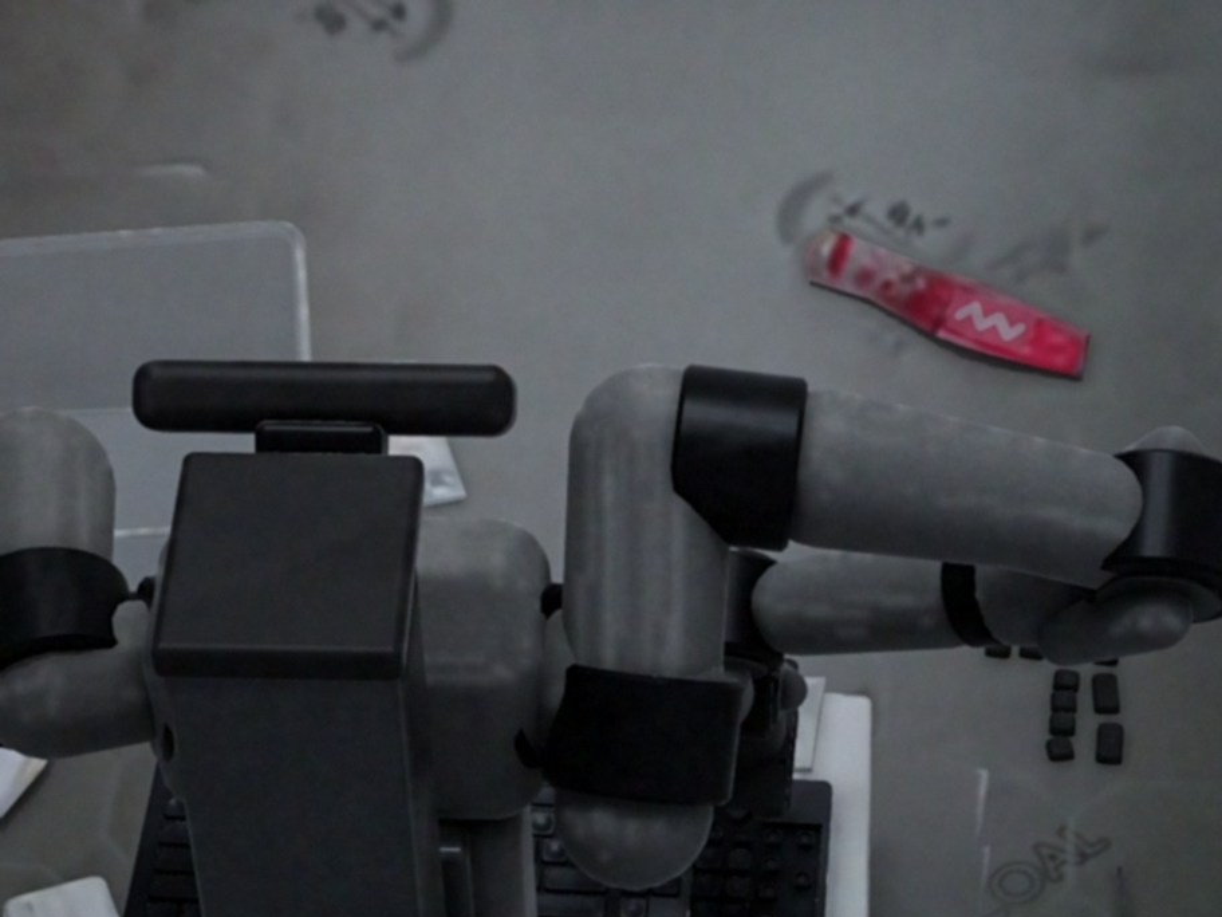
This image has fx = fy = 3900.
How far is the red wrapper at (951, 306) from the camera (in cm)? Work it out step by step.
Actual span ≈ 23.8 cm
Edge pixels: (803, 253), (1086, 354)
Span in the image = √((1086 - 803)² + (354 - 253)²) = 300 px
Distance = focal length × actual span / span in the image = 3900 × 23.8 / 300 = 309.4 cm
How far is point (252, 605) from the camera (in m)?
1.70
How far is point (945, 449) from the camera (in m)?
1.92
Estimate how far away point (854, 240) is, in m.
3.00
